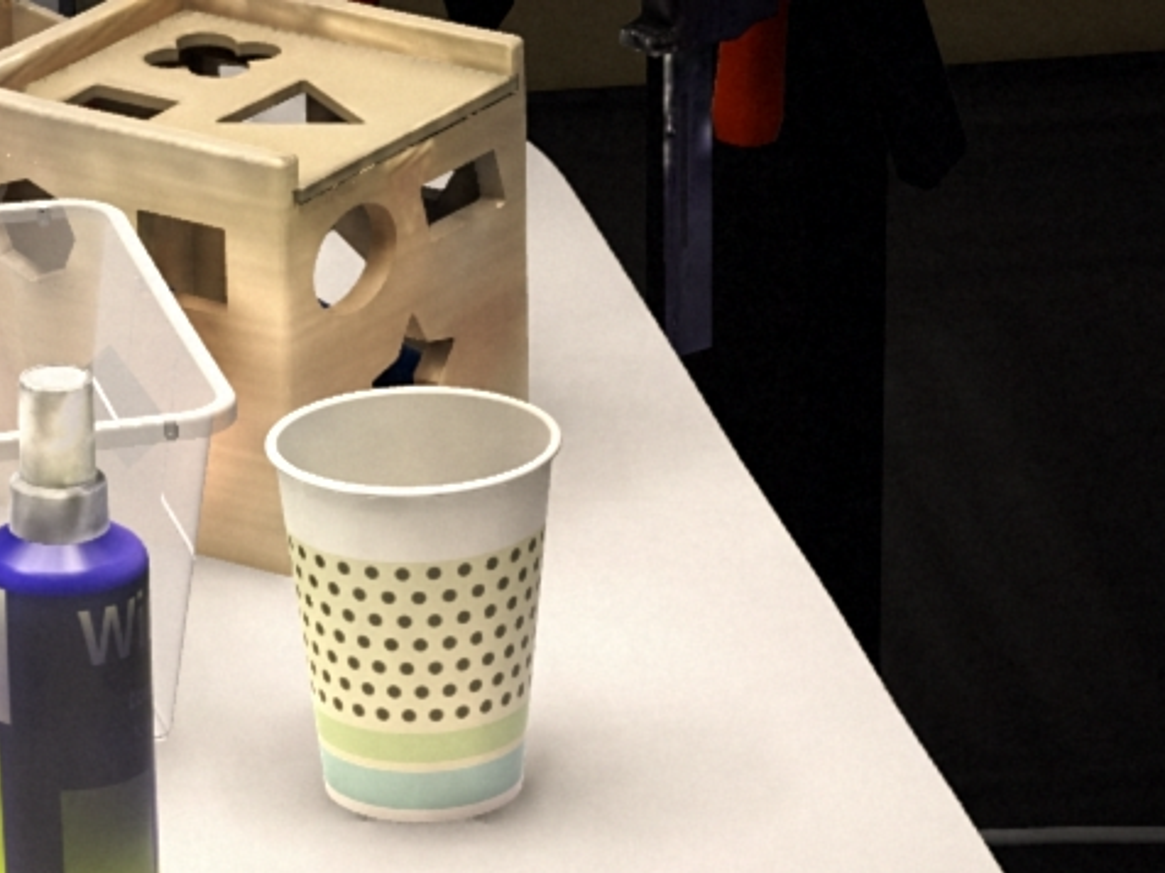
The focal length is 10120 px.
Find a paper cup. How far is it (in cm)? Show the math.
Pixel: (402, 707)
Edges: (414, 386), (414, 821)
Apparent size = 821 - 386 = 435 px
Real size ≈ 13.5 cm
Distance = focal length · real size / apparent size = 10120 · 13.5 / 435 = 314.1 cm
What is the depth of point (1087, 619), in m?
5.000
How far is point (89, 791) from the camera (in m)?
2.919
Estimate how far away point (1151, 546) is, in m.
5.085
